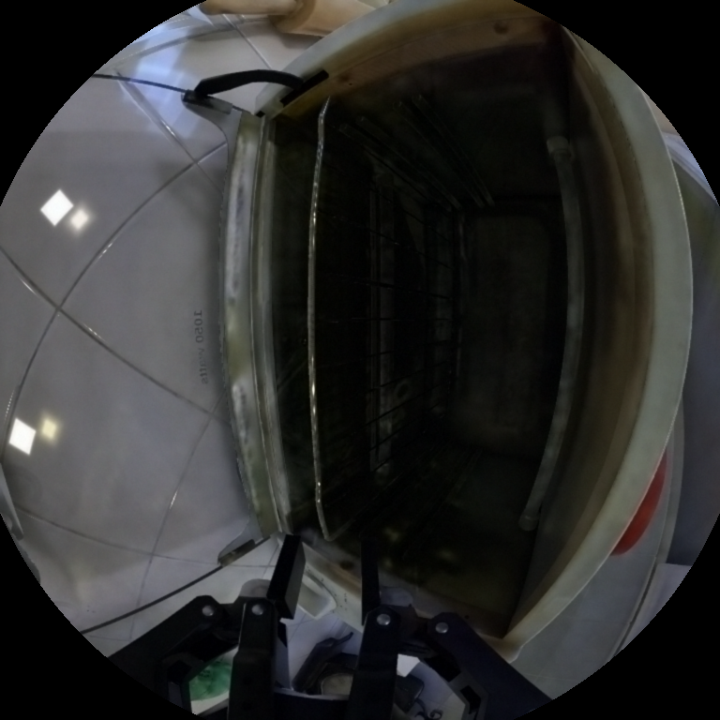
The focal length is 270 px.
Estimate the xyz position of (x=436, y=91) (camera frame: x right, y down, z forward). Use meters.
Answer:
(0.038, -0.134, 0.083)

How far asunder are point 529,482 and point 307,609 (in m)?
0.210

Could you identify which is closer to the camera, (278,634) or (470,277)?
(278,634)

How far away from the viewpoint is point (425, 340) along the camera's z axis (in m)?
0.284

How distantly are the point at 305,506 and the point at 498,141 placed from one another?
0.922 feet

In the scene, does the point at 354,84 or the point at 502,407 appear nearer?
the point at 354,84

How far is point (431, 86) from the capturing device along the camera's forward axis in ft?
0.261

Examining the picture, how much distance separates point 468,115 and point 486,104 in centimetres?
1.5

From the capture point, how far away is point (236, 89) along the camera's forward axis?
10.6 centimetres

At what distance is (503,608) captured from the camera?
0.086m

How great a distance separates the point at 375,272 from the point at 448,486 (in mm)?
185

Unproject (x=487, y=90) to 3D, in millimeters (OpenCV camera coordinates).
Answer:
(62, -132, 74)

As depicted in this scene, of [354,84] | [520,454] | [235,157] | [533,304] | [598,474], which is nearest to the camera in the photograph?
[598,474]

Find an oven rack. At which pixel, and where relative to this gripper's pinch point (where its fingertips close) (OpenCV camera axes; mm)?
(311, 290), offset (-7, -118, 4)

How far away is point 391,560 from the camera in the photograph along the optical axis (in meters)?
0.136

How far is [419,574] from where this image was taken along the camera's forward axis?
122mm

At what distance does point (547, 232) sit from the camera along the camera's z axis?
186mm

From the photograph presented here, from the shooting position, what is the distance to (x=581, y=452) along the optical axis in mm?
94
